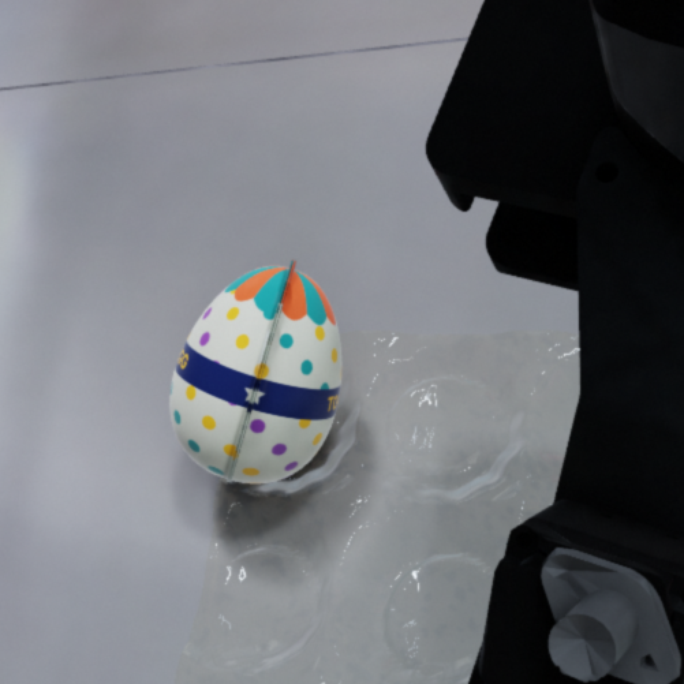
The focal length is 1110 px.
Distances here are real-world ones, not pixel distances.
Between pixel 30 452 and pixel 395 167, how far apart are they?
0.17 m

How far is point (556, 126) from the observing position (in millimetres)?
172

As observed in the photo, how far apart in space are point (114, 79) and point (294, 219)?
12.0cm

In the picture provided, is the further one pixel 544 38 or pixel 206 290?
pixel 206 290

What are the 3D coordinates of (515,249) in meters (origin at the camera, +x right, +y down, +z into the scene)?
(0.031, -0.017, 0.199)

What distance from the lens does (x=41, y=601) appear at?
0.36 meters

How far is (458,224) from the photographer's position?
38.7 centimetres

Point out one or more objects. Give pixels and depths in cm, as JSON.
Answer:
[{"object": "toy egg", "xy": [273, 339], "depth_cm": 31.4}]

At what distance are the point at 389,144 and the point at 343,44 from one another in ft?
0.19

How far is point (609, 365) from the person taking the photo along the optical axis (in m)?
0.15

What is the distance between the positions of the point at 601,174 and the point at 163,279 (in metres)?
0.27

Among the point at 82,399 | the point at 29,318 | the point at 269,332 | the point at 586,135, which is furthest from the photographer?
the point at 29,318

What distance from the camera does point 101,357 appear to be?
1.330ft

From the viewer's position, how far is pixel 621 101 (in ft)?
0.44

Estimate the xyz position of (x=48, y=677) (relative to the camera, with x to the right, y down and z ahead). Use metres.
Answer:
(-0.092, 0.105, 0.349)

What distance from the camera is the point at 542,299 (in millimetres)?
363

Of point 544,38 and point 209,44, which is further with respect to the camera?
point 209,44

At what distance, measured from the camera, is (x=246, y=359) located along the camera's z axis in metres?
0.31
